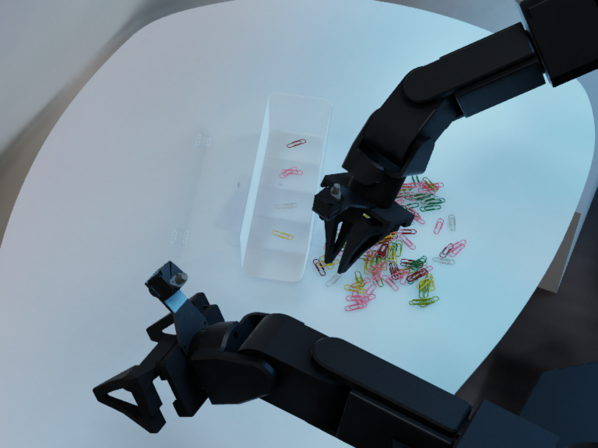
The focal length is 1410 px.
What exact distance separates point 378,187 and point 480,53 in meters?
0.190

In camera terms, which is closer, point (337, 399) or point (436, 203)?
point (337, 399)

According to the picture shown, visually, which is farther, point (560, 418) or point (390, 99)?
point (560, 418)

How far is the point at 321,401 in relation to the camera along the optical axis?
4.167 ft

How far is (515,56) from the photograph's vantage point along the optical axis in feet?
5.131

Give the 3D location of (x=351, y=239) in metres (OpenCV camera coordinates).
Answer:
(0.061, 0.018, 1.634)

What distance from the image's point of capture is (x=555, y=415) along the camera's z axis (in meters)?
1.857

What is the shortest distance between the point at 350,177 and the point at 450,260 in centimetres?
17.5

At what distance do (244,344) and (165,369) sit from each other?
7.9cm

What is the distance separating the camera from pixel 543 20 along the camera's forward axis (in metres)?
1.552

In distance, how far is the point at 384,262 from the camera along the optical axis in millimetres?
1722

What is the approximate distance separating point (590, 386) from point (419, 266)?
1.113 feet

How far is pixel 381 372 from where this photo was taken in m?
1.261

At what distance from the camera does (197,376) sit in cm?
132.5

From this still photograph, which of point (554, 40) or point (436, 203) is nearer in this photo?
point (554, 40)

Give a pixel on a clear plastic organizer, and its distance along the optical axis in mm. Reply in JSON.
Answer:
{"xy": [233, 148], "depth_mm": 1805}

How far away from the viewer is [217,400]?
1316 mm

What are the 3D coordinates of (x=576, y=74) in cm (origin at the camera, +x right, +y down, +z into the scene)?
(31.0, -16.7, 157.3)
